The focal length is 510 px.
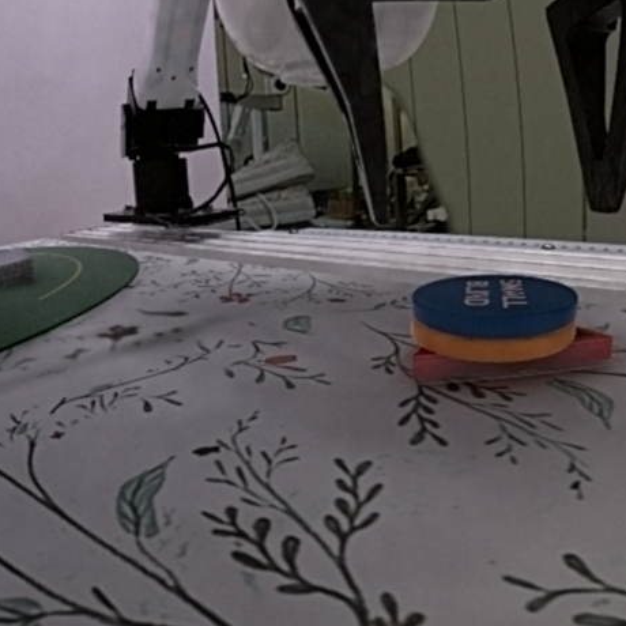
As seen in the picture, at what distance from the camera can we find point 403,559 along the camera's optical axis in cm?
7.3

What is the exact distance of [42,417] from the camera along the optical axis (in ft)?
0.404

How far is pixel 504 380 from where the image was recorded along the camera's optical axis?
0.429 feet

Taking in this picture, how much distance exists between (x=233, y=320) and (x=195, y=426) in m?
0.088

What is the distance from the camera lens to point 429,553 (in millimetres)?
73

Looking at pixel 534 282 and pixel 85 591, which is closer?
pixel 85 591

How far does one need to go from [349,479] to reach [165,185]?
18.77 inches

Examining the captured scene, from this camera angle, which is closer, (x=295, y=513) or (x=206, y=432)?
(x=295, y=513)

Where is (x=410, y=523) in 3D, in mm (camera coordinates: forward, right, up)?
(81, 16, -36)

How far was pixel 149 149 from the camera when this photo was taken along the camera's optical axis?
504 millimetres

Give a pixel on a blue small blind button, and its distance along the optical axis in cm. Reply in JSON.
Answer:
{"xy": [494, 297], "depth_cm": 13.6}

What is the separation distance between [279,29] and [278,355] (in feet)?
0.457

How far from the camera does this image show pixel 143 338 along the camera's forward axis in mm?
187

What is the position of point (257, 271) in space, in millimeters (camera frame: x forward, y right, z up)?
(296, -32, 24)

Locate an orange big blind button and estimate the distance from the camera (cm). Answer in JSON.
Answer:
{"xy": [422, 336], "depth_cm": 13.6}

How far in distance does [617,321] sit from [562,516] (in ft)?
0.369

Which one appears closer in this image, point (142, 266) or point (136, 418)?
point (136, 418)

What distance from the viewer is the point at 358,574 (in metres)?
0.070

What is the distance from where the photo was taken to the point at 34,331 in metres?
0.191
